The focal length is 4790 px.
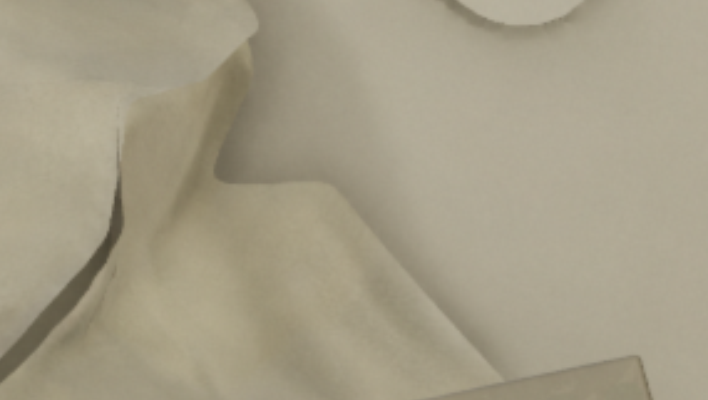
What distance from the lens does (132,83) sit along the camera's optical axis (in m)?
0.885

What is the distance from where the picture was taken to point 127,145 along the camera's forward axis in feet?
2.895

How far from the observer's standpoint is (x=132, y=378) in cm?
85.6

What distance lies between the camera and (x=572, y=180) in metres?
0.940

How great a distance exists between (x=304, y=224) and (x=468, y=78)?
0.045 metres

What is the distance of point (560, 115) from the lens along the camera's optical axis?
943 mm

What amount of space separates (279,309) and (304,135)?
0.036m

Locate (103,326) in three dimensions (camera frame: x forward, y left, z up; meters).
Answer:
(0.870, 0.046, -0.023)

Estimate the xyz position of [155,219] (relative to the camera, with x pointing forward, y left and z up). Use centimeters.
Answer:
(91.1, 3.8, -0.4)

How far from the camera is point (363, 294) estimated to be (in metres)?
0.929

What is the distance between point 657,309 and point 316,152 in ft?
0.240

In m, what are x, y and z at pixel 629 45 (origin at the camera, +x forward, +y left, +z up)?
(0.948, -0.055, 0.030)

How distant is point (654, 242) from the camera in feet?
3.076

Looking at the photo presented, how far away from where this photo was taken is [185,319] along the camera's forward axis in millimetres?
906

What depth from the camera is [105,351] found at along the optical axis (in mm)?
858
